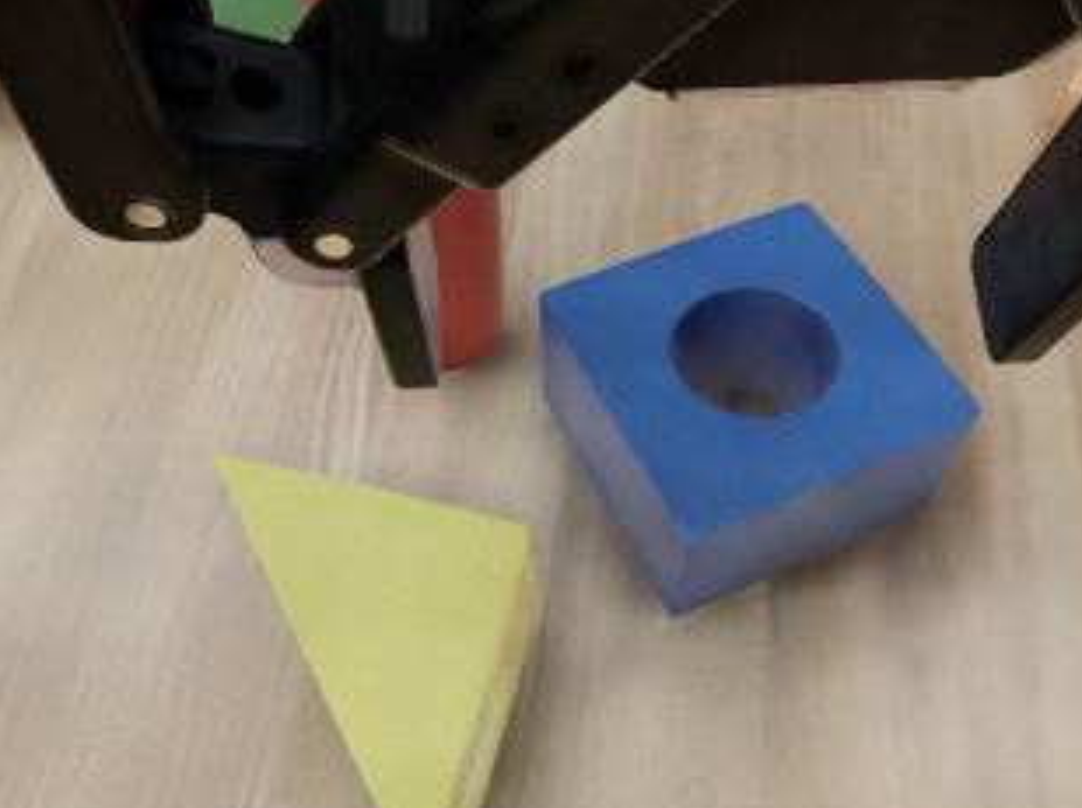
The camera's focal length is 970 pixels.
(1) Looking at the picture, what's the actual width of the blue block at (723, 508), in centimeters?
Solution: That'd be about 8.5 cm.
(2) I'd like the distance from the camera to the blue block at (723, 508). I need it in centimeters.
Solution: It's roughly 20.1 cm from the lens.
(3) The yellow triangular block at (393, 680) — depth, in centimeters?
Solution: I'd say 18.1 cm.
